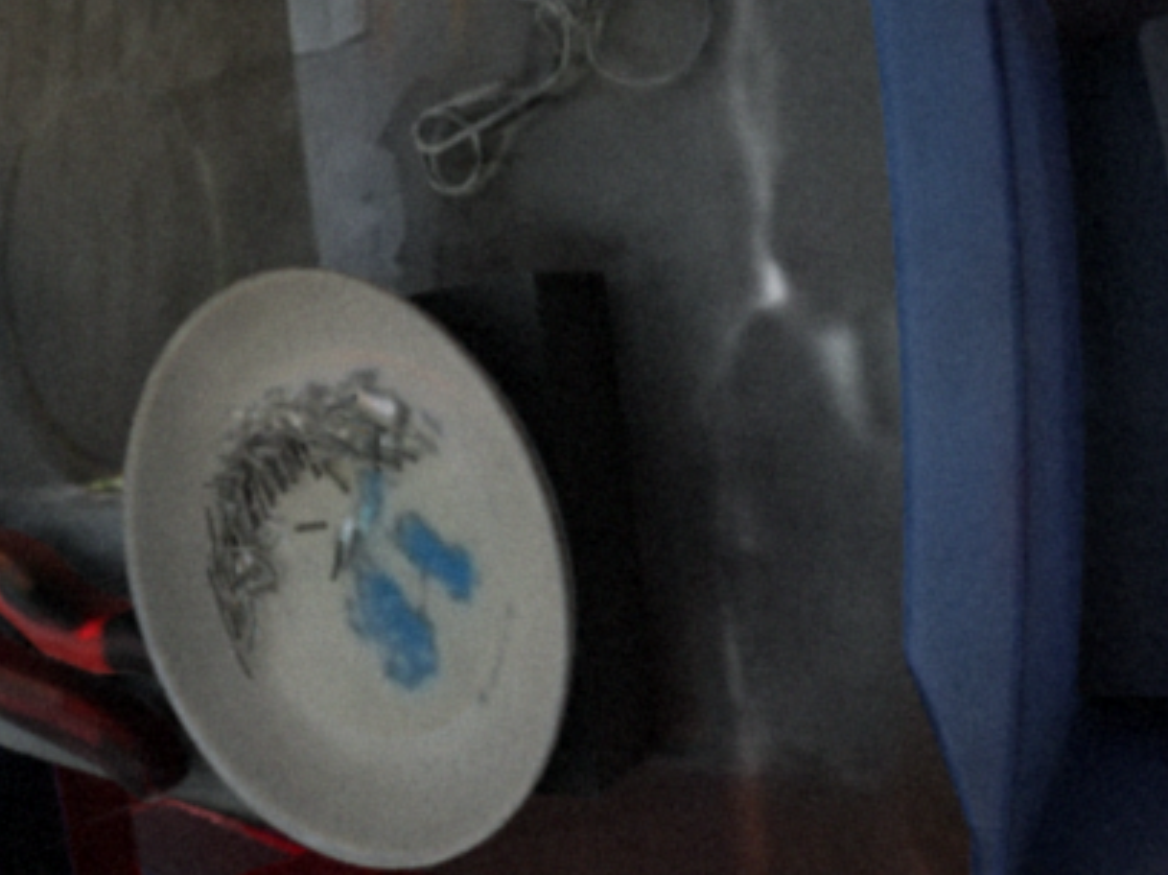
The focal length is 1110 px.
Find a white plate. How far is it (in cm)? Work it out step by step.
Location: (398, 764)
Edge pixels: (252, 276), (446, 860)
Span in the image = √((446 − 252)² + (860 − 276)²) = 615 px
Actual span ≈ 12.2 cm
Depth = focal length × actual span / span in the image = 1110 × 12.2 / 615 = 22.0 cm
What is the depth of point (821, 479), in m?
0.21
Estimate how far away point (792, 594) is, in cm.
21.4
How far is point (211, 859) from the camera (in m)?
1.36
